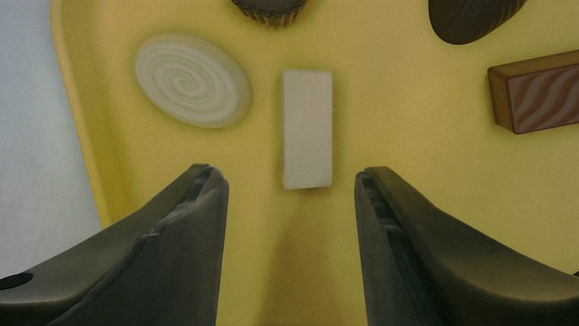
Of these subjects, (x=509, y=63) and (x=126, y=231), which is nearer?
(x=126, y=231)

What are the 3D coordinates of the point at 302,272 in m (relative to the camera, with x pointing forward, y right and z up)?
(0.208, 0.005, -0.037)

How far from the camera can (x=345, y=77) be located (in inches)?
7.71

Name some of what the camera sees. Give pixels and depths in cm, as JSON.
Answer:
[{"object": "white oval chocolate", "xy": [182, 61], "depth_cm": 18.4}]

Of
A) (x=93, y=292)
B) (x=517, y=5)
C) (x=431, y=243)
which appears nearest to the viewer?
(x=93, y=292)

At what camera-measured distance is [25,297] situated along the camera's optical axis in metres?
0.068

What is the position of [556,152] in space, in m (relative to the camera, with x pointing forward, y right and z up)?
(0.199, 0.087, 0.003)

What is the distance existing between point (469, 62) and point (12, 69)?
0.490 feet

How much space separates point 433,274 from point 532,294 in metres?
0.024

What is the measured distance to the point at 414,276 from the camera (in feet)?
0.302

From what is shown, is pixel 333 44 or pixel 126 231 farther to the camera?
pixel 333 44

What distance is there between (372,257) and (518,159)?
0.317ft

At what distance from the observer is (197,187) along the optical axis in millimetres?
122

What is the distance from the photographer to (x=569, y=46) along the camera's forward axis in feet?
0.632

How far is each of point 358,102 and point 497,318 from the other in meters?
0.140

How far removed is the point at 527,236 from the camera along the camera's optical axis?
0.669ft

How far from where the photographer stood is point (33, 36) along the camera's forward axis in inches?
7.83

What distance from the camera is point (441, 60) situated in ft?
0.638
